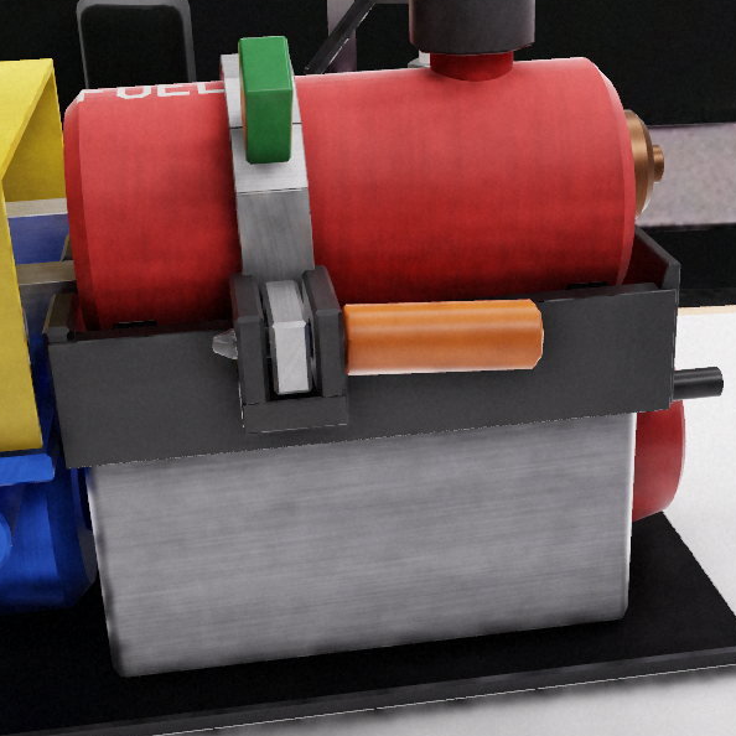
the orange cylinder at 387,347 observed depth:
273 millimeters.
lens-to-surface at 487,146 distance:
297 millimeters.
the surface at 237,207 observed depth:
284 millimeters.
